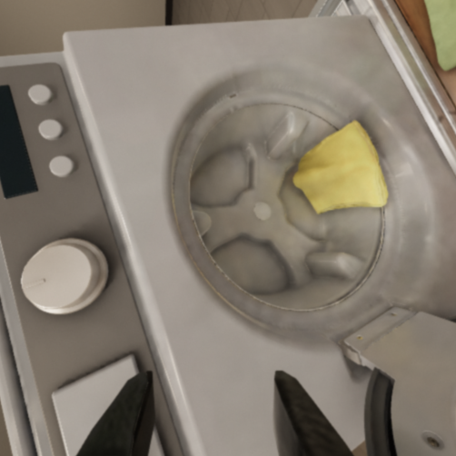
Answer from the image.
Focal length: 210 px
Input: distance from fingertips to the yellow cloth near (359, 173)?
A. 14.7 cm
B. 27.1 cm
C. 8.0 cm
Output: B
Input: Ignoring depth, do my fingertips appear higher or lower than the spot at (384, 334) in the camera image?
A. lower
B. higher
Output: A
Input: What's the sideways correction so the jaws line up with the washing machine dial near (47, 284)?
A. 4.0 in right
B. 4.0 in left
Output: B
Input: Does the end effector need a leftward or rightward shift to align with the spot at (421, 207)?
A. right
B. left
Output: A
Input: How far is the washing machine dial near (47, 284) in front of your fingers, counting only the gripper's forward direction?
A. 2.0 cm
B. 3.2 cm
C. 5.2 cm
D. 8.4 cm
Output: B
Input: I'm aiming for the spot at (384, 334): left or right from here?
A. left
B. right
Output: B
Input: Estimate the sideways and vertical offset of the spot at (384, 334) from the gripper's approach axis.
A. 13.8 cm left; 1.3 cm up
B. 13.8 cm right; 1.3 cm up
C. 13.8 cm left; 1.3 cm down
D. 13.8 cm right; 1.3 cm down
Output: D
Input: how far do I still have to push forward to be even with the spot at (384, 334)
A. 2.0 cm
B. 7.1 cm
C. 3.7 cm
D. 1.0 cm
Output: B
